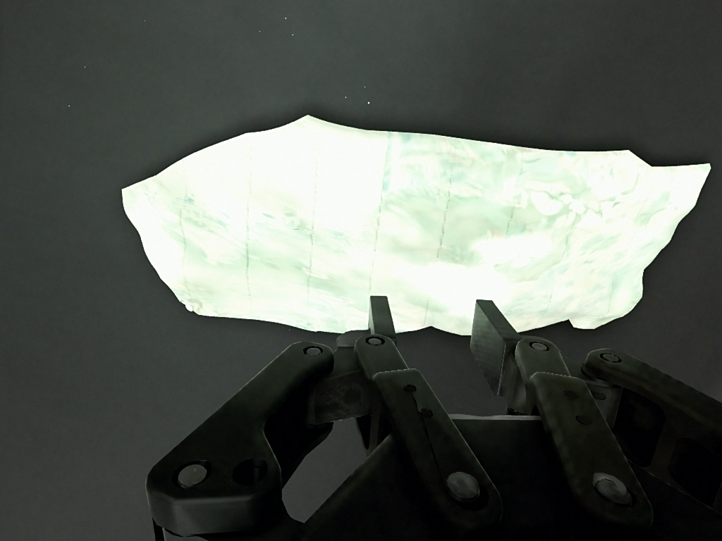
The distance from the camera to the surface at (x=491, y=60) is 222 mm.
The surface at (x=309, y=534) sits 67 mm from the camera.
The straight-line distance between the surface at (x=163, y=312) and the white cloth @ (x=314, y=175) is 142 mm.
From the viewpoint, the surface at (x=557, y=323) is farther than the surface at (x=379, y=158) by approximately 56 mm.
The z-distance from the camera to the surface at (x=163, y=312) is 276 mm.
The real-world distance between the surface at (x=309, y=534) and the surface at (x=142, y=508) is approximately 355 mm.
